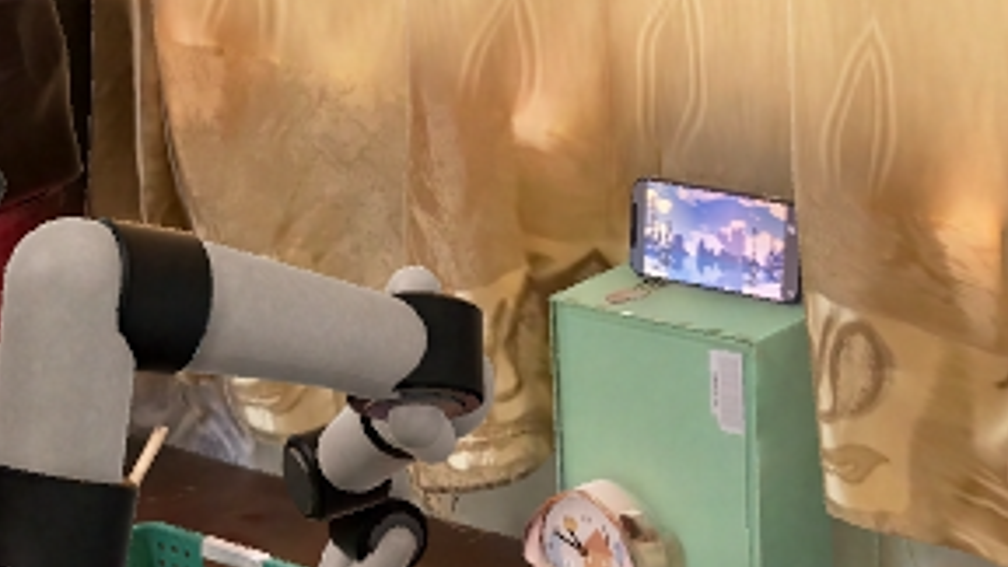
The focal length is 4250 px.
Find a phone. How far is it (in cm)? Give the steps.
Position in the image: (684, 239)
Opposite edges: (709, 290), (728, 189)
Apparent size = √((728 - 709)² + (290 - 189)²) = 103 px
Physical size ≈ 8.2 cm
Depth = focal length × physical size / apparent size = 4250 × 8.2 / 103 = 338.3 cm
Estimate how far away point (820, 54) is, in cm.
307.0
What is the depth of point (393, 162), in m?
3.491
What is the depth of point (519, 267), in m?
3.360
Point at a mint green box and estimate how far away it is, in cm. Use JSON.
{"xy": [764, 540], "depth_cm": 327.4}
